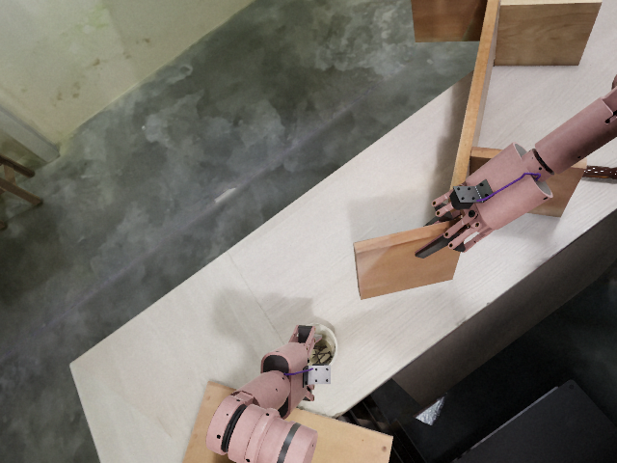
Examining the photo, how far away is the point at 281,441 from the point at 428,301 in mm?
497

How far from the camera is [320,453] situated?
79.2cm

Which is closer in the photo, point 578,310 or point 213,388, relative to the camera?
point 213,388

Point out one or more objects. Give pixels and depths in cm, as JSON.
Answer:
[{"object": "wooden board", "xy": [373, 257], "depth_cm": 69.3}, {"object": "crinkled plastic wrap", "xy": [428, 416], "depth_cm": 180.3}]

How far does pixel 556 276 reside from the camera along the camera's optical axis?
3.573ft

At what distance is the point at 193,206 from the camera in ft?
8.304

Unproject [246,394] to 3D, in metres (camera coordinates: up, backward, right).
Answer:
(-0.180, -0.511, -0.069)

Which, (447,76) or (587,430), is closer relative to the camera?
(587,430)

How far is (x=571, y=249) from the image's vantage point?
907 millimetres

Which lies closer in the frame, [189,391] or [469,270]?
[469,270]

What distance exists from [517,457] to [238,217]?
5.308ft

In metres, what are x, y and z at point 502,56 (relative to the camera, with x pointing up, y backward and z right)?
(0.375, -0.989, 0.416)

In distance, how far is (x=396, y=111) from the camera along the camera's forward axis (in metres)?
2.409

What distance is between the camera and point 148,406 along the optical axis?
93.5 centimetres

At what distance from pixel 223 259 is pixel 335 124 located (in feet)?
5.348

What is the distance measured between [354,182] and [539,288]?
510 mm

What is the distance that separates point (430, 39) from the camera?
1.090 m

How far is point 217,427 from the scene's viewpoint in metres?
0.453
